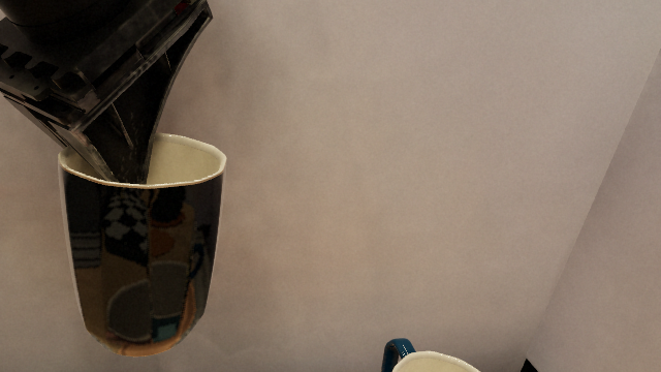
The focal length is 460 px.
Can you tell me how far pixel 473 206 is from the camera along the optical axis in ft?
1.535

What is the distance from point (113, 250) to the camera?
0.221 meters

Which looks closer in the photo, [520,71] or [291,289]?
[520,71]

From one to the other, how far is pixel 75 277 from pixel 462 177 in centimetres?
34.2

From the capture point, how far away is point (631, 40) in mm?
436

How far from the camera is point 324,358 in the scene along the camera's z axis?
50.1cm

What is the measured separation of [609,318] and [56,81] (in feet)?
1.727

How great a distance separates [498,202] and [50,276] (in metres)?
0.424

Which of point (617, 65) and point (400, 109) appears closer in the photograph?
point (400, 109)

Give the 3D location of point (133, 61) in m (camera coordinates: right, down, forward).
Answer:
(-0.096, -0.061, 0.224)

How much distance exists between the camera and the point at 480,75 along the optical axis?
411 mm

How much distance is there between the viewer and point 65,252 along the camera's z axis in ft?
1.253

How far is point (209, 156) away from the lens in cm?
27.6

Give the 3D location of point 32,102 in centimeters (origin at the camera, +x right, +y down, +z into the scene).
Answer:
(-14.0, -3.9, 21.4)

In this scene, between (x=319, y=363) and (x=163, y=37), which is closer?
(x=163, y=37)

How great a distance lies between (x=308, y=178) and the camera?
0.410 metres

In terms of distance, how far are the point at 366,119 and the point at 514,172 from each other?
17.4cm
